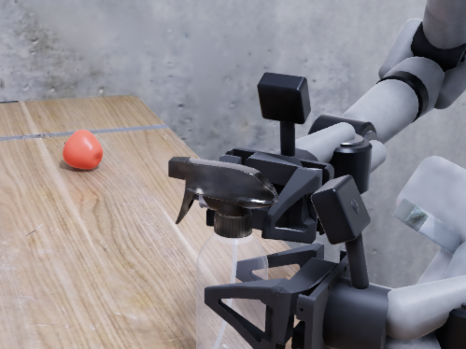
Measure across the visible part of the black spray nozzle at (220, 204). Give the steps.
Real size ≈ 6.0 cm
Endpoints: (216, 234), (226, 162)
Apparent size = √((226 - 216)² + (234 - 162)²) = 73 px
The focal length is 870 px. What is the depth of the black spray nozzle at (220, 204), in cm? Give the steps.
Distance from the camera = focal length · real size / apparent size = 870 · 6.0 / 73 = 71.5 cm
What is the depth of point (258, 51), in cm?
171.2
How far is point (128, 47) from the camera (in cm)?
164.5
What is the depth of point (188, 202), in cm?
72.3
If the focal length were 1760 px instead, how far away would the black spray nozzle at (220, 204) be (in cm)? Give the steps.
Distance from the camera = focal length · real size / apparent size = 1760 · 6.0 / 73 = 144.7 cm
